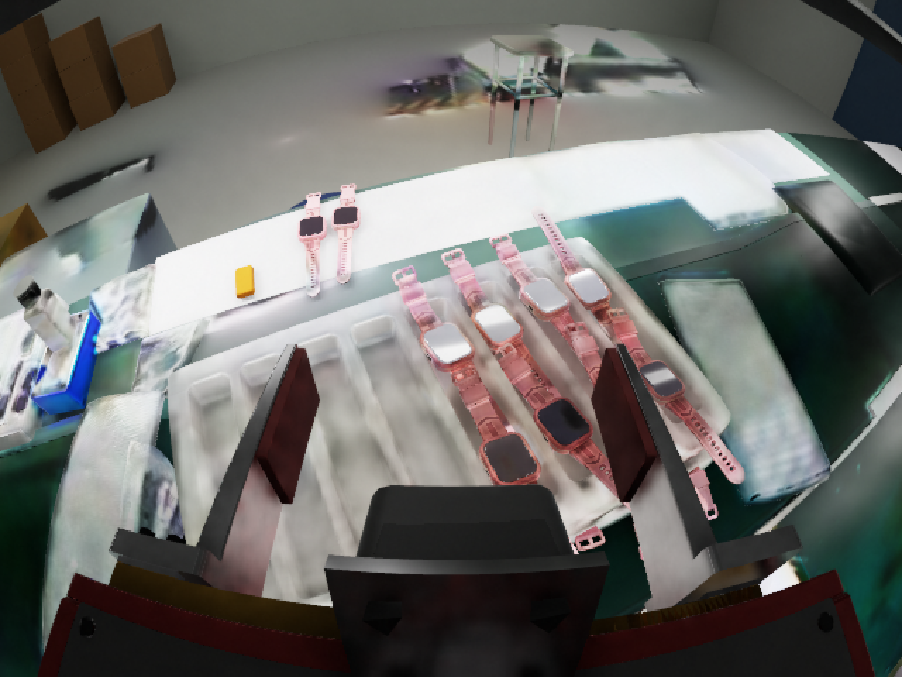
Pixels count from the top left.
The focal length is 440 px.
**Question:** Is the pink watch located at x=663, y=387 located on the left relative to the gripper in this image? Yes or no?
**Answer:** No

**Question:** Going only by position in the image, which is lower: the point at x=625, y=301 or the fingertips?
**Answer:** The fingertips

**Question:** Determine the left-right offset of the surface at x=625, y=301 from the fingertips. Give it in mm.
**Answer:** Right 198 mm

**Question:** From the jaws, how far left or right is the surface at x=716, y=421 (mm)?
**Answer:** Right 267 mm

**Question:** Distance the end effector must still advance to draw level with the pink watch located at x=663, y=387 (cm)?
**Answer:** 18.6 cm

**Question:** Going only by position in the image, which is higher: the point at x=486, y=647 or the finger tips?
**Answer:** The finger tips

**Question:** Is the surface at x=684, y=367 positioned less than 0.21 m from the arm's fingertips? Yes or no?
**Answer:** No

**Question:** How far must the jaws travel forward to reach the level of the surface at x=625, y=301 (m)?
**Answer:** 0.298 m

